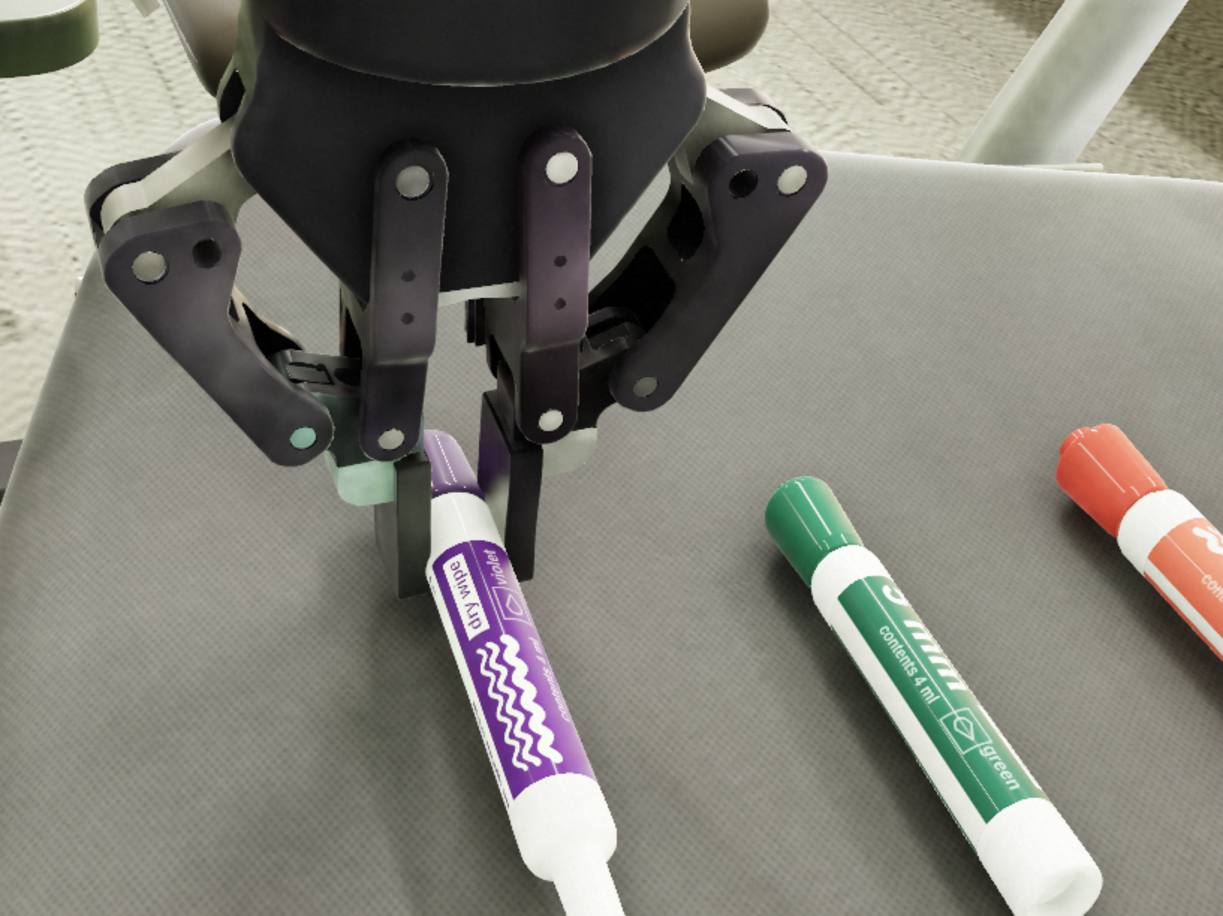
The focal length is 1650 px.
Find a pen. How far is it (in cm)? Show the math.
Position in the image: (563, 853)
Edges: (485, 745), (570, 716)
Size in the image = sqrt((570 - 485)**2 + (745 - 716)**2) = 90 px
Actual size ~ 1.7 cm
Depth = focal length * actual size / size in the image = 1650 * 1.7 / 90 = 31.2 cm
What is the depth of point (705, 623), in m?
0.361
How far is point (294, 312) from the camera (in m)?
0.435
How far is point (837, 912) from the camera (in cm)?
30.4
